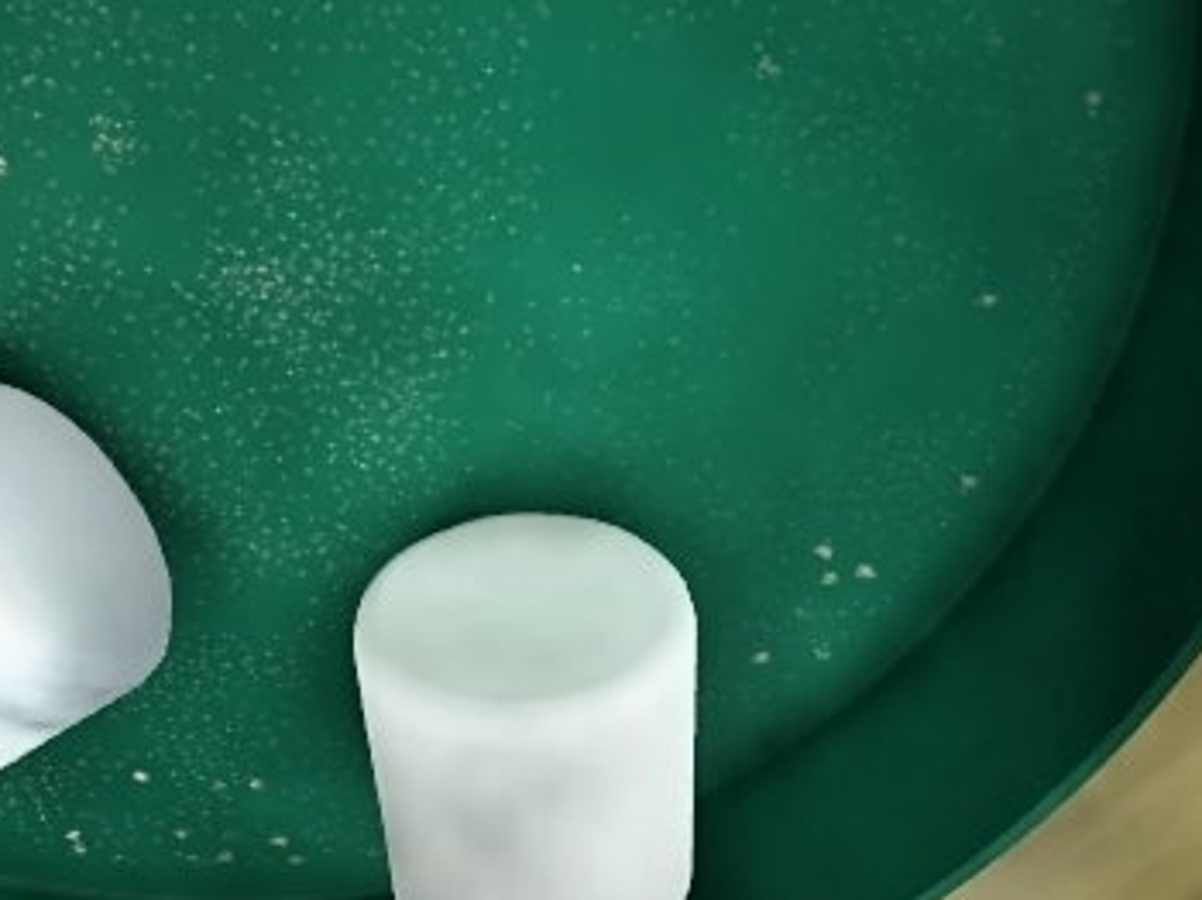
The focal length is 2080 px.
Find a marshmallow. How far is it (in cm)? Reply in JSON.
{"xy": [554, 647], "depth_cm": 16.3}
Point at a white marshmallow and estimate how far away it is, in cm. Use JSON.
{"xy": [1, 595], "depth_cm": 15.1}
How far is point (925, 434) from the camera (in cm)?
17.4
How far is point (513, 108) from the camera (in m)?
0.156
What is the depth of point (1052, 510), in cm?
17.7
